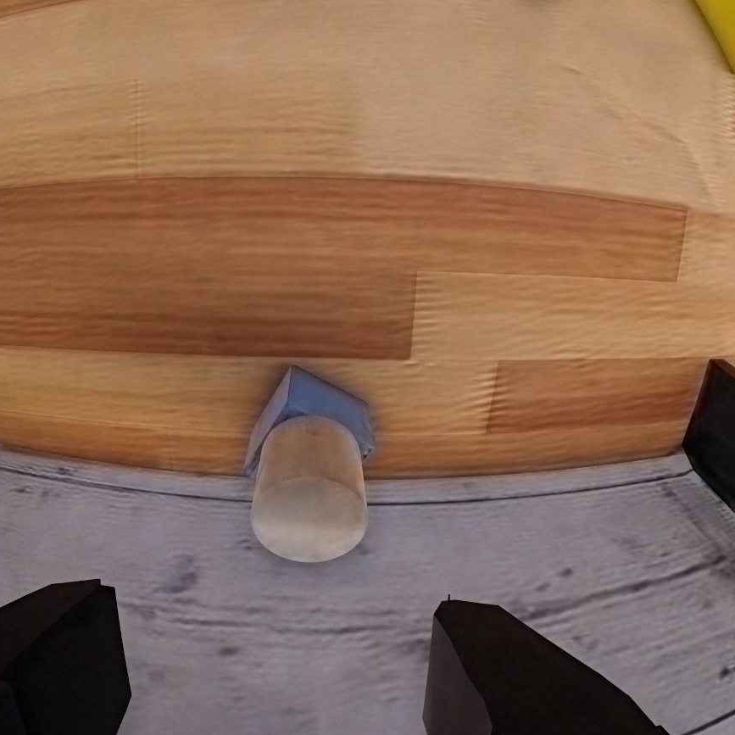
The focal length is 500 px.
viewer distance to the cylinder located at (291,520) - 0.12 metres
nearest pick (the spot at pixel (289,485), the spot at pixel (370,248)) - the spot at pixel (289,485)
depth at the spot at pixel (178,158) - 0.13 metres
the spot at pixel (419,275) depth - 0.16 metres
